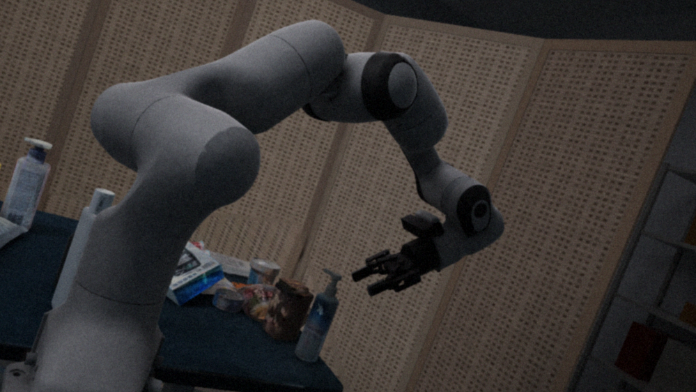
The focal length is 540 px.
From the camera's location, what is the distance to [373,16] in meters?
2.105

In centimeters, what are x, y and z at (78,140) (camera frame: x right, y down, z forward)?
(-101.3, -20.8, 201.9)

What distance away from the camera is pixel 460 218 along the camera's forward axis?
108.9 cm

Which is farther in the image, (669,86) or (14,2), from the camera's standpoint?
(14,2)

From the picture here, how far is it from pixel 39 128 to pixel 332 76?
5.387ft

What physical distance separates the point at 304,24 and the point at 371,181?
128.6 centimetres

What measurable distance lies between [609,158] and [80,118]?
1.802m

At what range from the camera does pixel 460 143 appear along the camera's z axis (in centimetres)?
183.2

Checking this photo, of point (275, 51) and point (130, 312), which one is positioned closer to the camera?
point (130, 312)

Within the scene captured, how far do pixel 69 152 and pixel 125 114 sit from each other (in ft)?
5.257

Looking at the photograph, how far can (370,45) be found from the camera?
2.115m

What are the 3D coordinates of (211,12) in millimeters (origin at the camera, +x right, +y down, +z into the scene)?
(-517, -695, 2036)

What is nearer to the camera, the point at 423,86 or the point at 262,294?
the point at 423,86

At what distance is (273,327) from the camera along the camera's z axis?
3.601 ft

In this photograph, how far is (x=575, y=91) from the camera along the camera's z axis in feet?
5.175

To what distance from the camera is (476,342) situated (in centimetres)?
162.4

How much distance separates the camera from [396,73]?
0.780m
